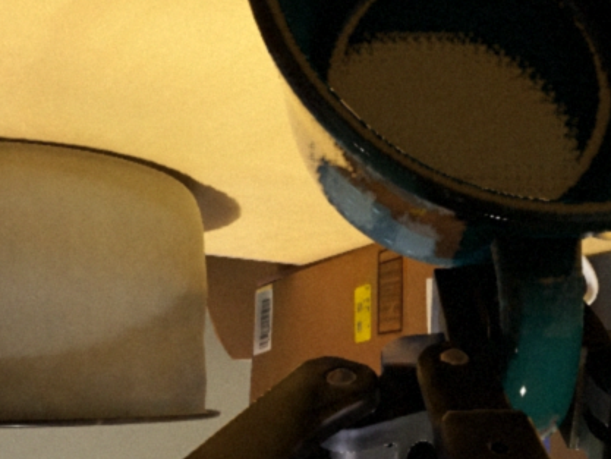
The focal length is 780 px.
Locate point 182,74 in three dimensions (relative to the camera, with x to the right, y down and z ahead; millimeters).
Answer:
(-52, -66, 339)

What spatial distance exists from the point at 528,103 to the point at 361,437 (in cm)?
12.5

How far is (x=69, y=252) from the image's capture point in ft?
1.362

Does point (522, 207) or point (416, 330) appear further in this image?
point (416, 330)

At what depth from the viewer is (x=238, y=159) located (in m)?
0.460

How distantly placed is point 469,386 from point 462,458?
0.076 ft

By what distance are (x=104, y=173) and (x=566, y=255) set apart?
0.349 meters

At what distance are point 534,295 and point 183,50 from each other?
0.224 m

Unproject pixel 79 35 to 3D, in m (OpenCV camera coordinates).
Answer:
(-0.085, -0.073, 0.305)

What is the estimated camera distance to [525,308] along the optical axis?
0.410 ft

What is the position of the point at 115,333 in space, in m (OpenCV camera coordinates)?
(-0.101, 0.055, 0.422)

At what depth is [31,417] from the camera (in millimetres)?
392

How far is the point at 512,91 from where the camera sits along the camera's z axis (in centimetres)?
20.9

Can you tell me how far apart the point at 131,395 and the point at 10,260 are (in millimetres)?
93

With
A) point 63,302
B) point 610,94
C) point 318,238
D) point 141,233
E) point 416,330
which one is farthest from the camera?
point 318,238

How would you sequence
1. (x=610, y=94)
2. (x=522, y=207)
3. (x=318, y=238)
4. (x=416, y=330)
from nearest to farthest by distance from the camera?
(x=522, y=207)
(x=610, y=94)
(x=416, y=330)
(x=318, y=238)

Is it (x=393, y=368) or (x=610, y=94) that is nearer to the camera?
(x=393, y=368)

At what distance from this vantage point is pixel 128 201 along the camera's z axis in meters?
0.443

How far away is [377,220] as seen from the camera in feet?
0.561

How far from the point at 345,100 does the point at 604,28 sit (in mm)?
74

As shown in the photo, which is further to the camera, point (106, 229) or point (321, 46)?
point (106, 229)

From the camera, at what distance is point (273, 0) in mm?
123

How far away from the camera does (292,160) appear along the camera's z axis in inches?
18.17
